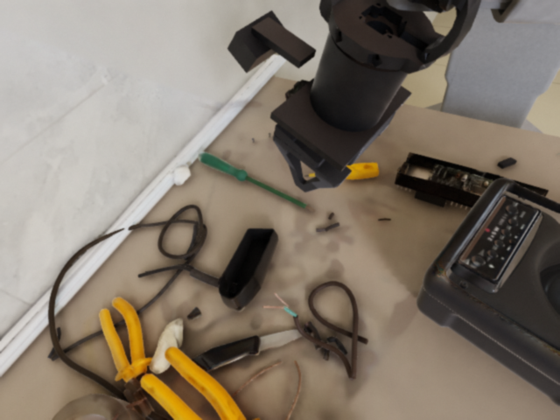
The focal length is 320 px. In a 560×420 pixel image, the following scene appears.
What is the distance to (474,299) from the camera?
0.837 feet

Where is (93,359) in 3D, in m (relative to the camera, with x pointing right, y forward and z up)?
(-0.235, 0.406, -0.187)

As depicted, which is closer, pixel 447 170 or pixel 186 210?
pixel 447 170

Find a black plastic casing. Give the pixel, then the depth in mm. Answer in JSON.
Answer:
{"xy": [249, 273], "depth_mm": 439}

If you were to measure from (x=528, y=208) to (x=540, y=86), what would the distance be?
0.48 metres

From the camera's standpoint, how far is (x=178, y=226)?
51.3 centimetres

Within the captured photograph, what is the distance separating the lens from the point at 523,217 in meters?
0.28

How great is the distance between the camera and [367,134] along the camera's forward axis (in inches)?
9.27

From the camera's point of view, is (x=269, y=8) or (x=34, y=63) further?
(x=269, y=8)

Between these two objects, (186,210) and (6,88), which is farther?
(186,210)

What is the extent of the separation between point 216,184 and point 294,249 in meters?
0.19

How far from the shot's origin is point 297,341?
14.91 inches

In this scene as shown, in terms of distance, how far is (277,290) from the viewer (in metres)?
0.42

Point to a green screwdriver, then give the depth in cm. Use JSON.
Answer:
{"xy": [211, 163], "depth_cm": 56.3}

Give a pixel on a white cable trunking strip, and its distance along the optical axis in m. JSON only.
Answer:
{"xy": [110, 244], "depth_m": 0.497}

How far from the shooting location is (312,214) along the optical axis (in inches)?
19.06

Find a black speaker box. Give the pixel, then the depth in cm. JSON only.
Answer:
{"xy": [444, 305], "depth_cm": 28.4}

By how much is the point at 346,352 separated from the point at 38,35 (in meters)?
0.49

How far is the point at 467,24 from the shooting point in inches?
5.99

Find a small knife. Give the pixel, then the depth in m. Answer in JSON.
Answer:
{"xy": [218, 354], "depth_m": 0.371}

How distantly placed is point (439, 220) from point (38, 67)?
53.5 centimetres

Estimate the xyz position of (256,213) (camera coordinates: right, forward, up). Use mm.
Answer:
(-36, 502, -6)
